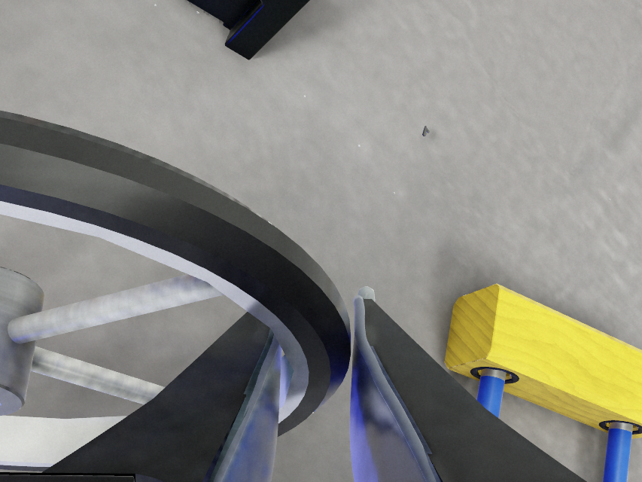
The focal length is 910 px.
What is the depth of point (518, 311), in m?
0.295
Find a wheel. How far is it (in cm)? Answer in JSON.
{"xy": [267, 264], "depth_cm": 9.8}
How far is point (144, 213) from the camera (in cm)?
8.8
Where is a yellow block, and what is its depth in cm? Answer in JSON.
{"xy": [548, 358], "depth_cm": 29.6}
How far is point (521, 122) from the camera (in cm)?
35.7
